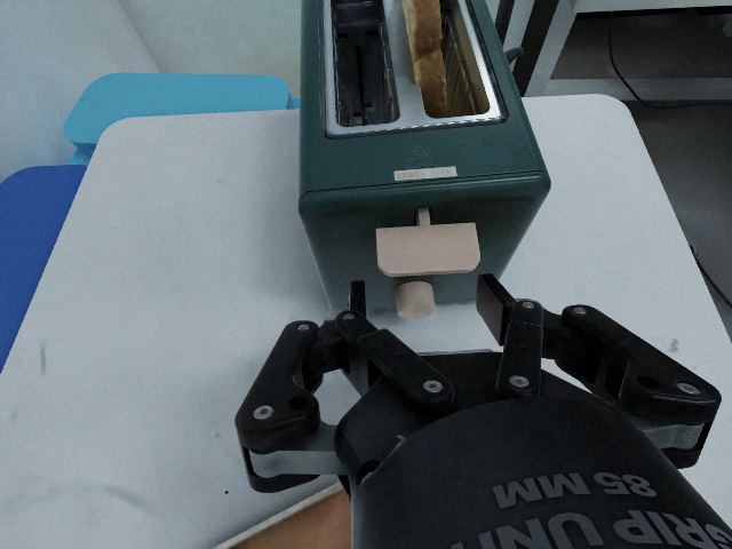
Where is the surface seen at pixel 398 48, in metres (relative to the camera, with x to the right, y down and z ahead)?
(0.020, -0.136, 0.226)

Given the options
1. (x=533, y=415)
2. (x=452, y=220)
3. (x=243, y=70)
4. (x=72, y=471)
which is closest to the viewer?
(x=533, y=415)

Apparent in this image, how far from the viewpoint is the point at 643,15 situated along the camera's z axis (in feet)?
4.27

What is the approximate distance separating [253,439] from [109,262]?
34.4 centimetres

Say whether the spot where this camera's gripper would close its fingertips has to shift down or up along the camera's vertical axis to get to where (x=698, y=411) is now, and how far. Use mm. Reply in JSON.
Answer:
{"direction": "down", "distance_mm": 29}

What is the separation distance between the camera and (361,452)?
0.10m

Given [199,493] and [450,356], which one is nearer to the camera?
[450,356]

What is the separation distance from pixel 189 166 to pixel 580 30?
1477 millimetres

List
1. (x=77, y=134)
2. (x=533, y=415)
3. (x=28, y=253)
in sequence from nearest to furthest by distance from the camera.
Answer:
(x=533, y=415), (x=28, y=253), (x=77, y=134)

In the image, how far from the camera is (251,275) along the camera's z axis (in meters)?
0.35

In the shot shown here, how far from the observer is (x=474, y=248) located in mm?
181

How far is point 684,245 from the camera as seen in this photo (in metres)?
0.34

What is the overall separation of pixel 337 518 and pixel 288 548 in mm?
37

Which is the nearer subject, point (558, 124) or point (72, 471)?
point (72, 471)

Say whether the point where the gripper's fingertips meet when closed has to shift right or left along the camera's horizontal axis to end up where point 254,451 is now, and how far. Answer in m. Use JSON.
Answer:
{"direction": "left", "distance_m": 0.062}

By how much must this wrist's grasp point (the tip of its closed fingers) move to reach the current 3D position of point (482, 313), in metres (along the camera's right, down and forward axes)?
(0.031, 0.012, -0.012)

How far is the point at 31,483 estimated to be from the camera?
0.926ft

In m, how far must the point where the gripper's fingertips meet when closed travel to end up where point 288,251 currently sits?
0.18

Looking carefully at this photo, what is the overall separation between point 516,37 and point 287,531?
0.90 m

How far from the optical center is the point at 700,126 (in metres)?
1.08

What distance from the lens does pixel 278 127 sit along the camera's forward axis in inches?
17.01

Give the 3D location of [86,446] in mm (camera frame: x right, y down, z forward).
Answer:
(-217, 134, 291)

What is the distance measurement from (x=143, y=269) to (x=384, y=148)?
285mm

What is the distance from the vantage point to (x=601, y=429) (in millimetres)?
69

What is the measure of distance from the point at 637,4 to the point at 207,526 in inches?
39.29

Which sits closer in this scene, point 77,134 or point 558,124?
point 558,124

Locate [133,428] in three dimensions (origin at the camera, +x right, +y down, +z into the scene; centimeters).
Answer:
(-18.3, 12.1, 29.5)
